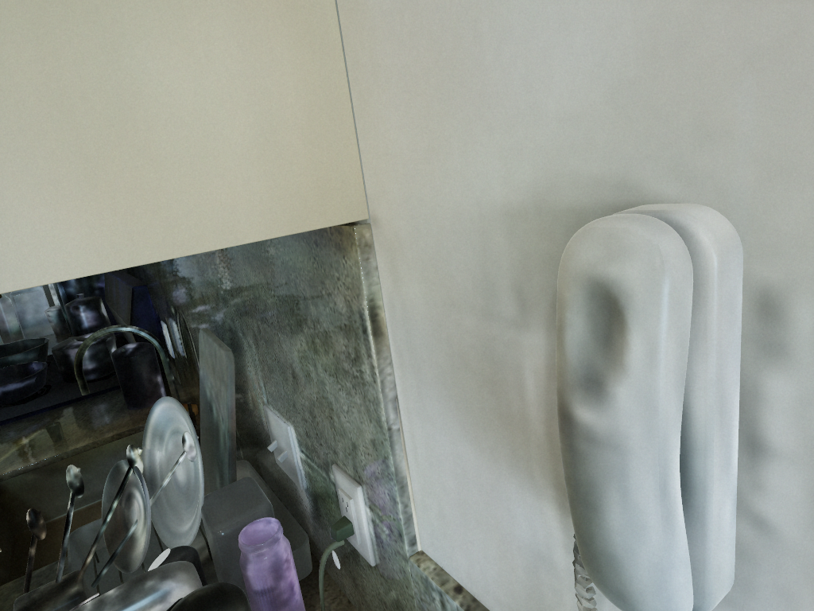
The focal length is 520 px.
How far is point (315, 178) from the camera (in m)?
0.443
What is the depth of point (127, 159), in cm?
36.3
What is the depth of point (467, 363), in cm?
41.3
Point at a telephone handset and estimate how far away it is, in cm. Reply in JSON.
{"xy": [638, 269], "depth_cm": 20.5}
